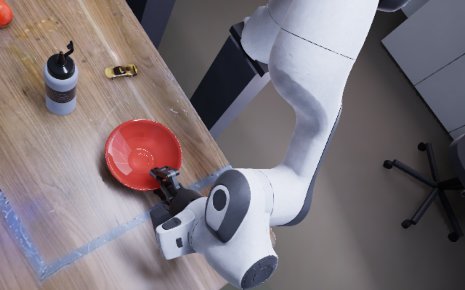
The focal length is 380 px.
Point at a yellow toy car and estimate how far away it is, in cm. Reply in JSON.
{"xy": [130, 73], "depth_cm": 92.3}
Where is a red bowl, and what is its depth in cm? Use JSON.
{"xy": [128, 158], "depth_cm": 85.2}
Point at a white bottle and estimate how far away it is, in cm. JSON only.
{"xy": [59, 91], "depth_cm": 73.8}
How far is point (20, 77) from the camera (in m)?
0.832
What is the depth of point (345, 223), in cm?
208.8
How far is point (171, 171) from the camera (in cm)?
72.1
